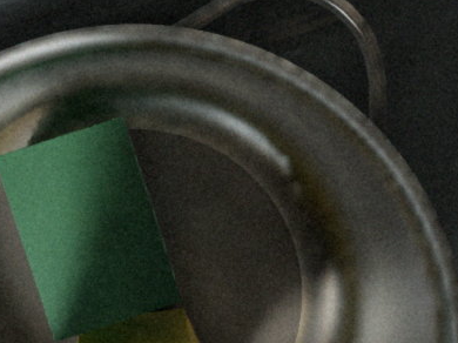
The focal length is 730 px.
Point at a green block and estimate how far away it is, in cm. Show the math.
Pixel: (112, 276)
Edge pixels: (58, 136), (119, 321)
Size in pixels = √((119 - 58)² + (321 - 136)²) = 195 px
Actual size ≈ 3.8 cm
Depth = focal length × actual size / size in pixels = 730 × 3.8 / 195 = 14.2 cm
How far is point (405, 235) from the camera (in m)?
0.141
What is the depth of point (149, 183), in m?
0.182
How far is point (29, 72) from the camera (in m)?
0.135
